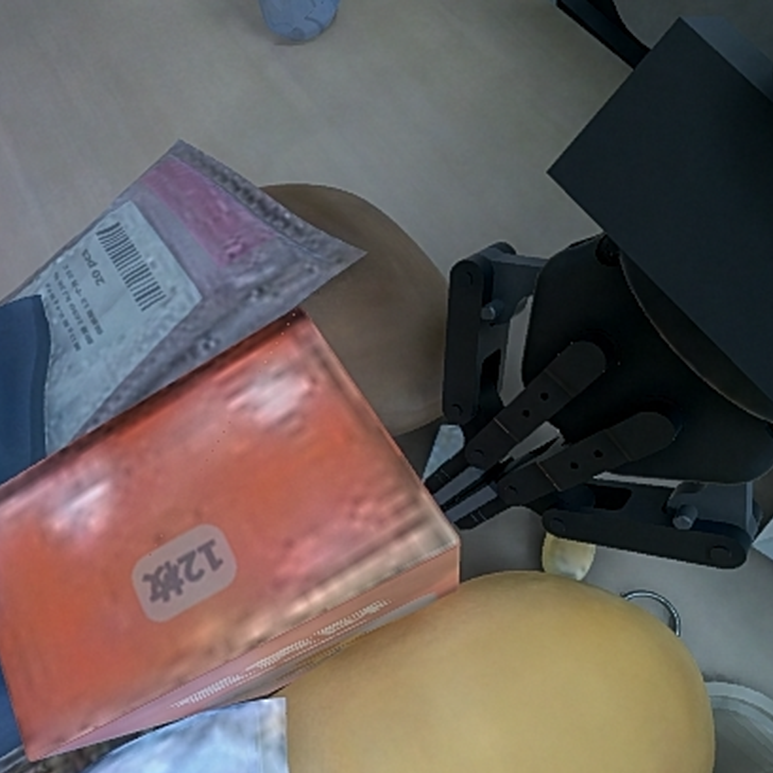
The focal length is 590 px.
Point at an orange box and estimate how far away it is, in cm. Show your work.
Location: (120, 566)
Endpoints: (3, 672), (393, 438)
Span in the image = sqrt((393 - 3)^2 + (672 - 438)^2) = 455 px
True span: about 9.6 cm
Depth = focal length * true span / span in the image = 590 * 9.6 / 455 = 12.4 cm
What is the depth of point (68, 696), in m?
0.122
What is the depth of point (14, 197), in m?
0.409
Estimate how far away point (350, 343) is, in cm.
22.9
